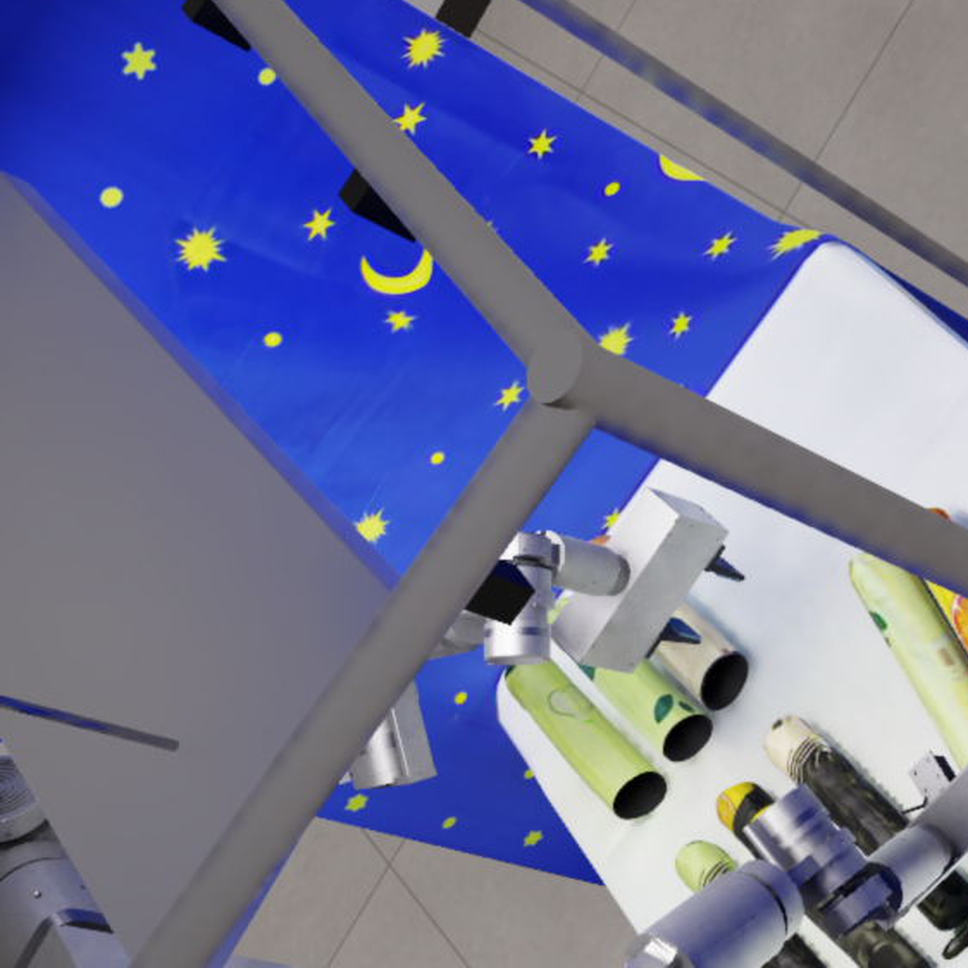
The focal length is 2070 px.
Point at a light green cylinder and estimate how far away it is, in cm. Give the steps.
Position in the image: (620, 786)
Edges: (561, 755), (604, 715)
Apparent size = sqrt((604 - 561)^2 + (755 - 715)^2) = 59 px
True size ≈ 5.6 cm
Distance from the camera = focal length * true size / apparent size = 2070 * 5.6 / 59 = 196.5 cm
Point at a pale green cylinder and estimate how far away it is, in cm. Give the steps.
Position in the image: (960, 689)
Edges: (900, 666), (953, 636)
Apparent size = sqrt((953 - 900)^2 + (666 - 636)^2) = 61 px
True size ≈ 5.1 cm
Distance from the camera = focal length * true size / apparent size = 2070 * 5.1 / 61 = 173.1 cm
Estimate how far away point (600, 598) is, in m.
1.713
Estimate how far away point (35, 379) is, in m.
1.267
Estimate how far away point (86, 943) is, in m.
1.451
